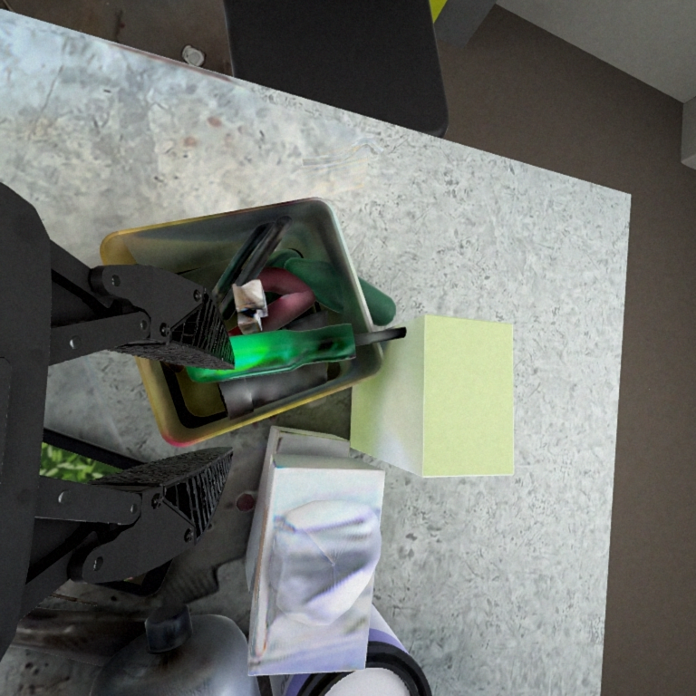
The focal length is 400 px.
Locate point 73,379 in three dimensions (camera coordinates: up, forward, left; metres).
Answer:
(-0.022, 0.279, 0.190)

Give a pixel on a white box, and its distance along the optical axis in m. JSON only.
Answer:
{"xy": [327, 497], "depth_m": 0.219}

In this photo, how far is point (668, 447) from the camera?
1564 millimetres

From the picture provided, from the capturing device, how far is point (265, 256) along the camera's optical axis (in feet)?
0.853

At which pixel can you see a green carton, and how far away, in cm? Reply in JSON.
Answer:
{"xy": [412, 424], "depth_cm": 23.0}

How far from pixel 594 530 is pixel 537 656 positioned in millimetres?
128

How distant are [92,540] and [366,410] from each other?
214mm

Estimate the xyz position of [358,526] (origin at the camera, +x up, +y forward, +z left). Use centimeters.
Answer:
(-9.6, 21.7, -0.6)

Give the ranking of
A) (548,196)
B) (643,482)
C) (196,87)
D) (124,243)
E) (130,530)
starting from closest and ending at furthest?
1. (130,530)
2. (124,243)
3. (196,87)
4. (548,196)
5. (643,482)

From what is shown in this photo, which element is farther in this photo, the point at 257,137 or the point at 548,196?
the point at 548,196

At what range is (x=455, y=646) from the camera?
1.132 ft

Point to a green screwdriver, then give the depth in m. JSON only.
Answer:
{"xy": [314, 343], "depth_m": 0.237}

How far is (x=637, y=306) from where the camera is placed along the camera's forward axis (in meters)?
1.593

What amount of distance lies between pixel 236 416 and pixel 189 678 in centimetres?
13.9

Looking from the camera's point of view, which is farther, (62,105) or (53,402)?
(62,105)

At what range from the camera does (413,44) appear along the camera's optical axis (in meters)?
0.799

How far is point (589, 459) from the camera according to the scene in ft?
1.347

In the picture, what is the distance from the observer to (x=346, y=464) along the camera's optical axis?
244 millimetres

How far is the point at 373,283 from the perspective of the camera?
35.7 cm

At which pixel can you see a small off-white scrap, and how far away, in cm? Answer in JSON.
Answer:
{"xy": [246, 308], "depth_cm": 25.3}

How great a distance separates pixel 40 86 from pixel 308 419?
314mm
